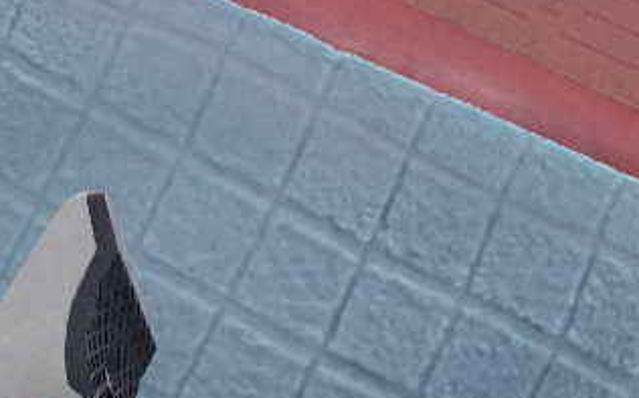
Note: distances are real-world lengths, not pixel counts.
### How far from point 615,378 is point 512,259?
4.9 cm

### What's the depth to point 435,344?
26.8 cm

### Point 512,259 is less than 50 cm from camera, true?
yes

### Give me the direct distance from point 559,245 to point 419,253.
4.4 cm

